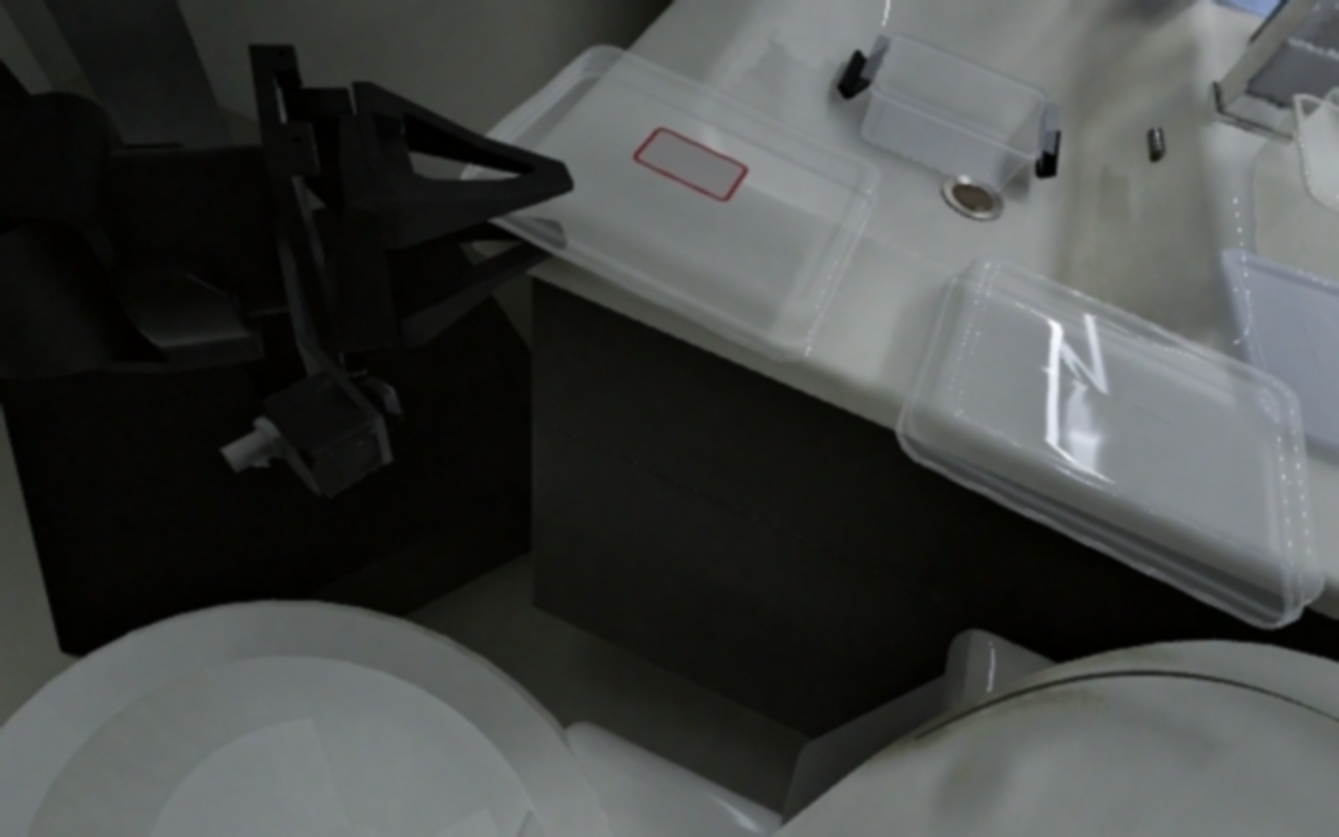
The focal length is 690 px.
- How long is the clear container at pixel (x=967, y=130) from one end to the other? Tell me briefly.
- About 0.204 meters, I think.
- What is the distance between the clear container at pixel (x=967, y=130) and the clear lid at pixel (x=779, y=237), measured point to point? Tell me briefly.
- Best guess: 0.415 meters.
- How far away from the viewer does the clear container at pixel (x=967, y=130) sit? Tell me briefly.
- About 0.596 meters.
